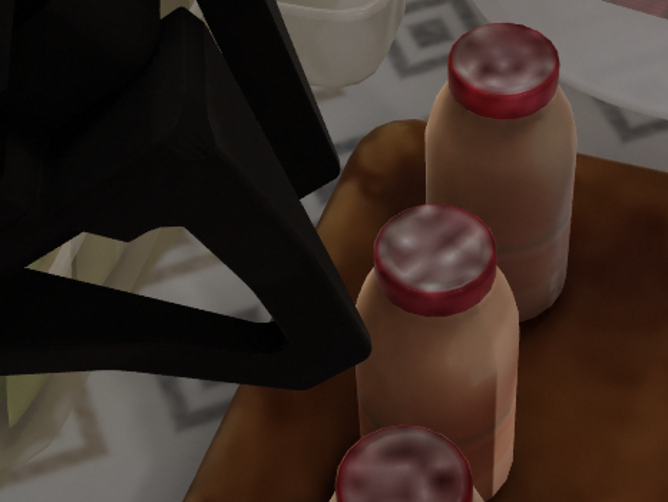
If I drew a straight line from the spot at pixel [390, 139] to the spot at pixel [283, 221], how long would it be?
A: 26.5cm
B: 14.1cm
A
Next, the distance between the spot at pixel [469, 102] and the spot at pixel [178, 177].
A: 19.6cm
B: 36.7cm
A
Is it the spot at pixel [91, 304] or the spot at pixel [390, 139] that's farther from the camera?
A: the spot at pixel [91, 304]
B: the spot at pixel [390, 139]
B
What's the depth to the spot at pixel [469, 102]?
A: 10.6cm
B: 5.6cm
C: 37.7cm
D: 20.0cm
C
Which of these is closer to the viewer: the spot at pixel [283, 221] or the spot at pixel [509, 69]?
A: the spot at pixel [283, 221]
B: the spot at pixel [509, 69]
A
